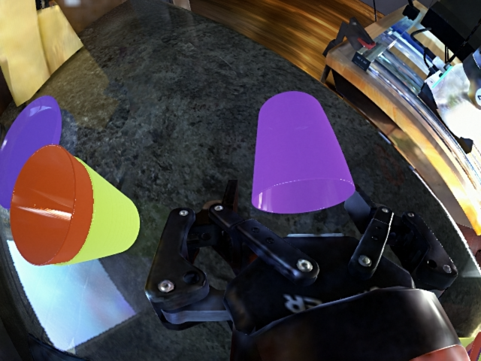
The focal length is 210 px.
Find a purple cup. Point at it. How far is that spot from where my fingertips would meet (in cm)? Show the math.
Where the fingertips would meet: at (291, 184), depth ≈ 17.0 cm
Purple cup: at (282, 170), depth ≈ 12.6 cm
Forward = object depth - fingertip depth = 12.6 - 17.0 = -4.4 cm
Right of the fingertips ≈ -1.7 cm
Down from the fingertips ≈ -0.9 cm
Total distance = √(forward² + right² + down²) = √((-4.4)² + (-1.7)² + (-0.9)²) = 4.8 cm
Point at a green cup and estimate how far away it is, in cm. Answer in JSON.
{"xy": [104, 229], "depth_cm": 11.7}
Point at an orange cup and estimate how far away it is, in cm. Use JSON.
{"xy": [55, 205], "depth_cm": 13.2}
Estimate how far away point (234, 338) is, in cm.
5.4
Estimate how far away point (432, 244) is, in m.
0.077
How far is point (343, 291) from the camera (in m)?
0.065
